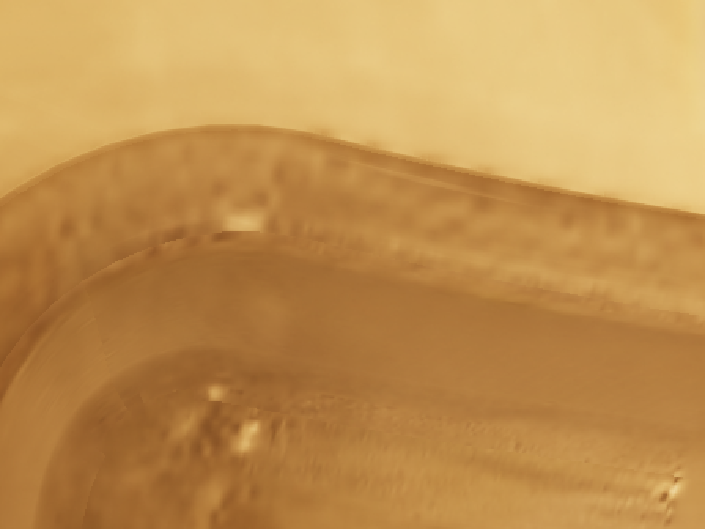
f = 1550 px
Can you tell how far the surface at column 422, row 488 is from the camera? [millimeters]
230
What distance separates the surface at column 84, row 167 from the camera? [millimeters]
161
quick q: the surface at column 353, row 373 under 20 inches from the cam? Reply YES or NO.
YES
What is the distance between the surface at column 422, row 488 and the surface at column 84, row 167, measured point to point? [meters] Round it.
0.09
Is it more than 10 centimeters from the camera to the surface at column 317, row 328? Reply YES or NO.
YES
